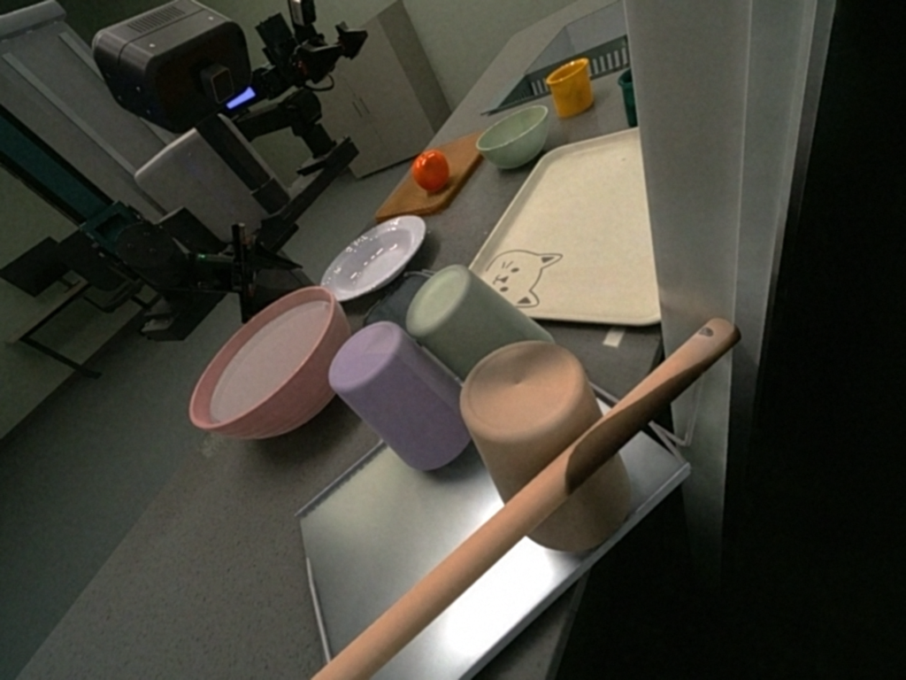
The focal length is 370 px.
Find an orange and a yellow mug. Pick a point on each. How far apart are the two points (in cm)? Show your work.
Orange: pixel (426, 174), depth ≈ 72.1 cm
Yellow mug: pixel (577, 99), depth ≈ 70.8 cm
Difference in the image plane ≈ 32.2 cm
Depth difference = 72.1 - 70.8 = 1.3 cm
Total distance = √(difference in the image plane² + depth difference²) = √(32.2² + 1.3²) = 32.2 cm
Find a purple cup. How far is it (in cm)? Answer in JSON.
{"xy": [394, 397], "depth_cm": 25.8}
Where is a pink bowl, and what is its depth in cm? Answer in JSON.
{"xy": [309, 388], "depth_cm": 42.4}
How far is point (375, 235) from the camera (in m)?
0.727
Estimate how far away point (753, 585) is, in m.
0.739
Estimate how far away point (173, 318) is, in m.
0.664
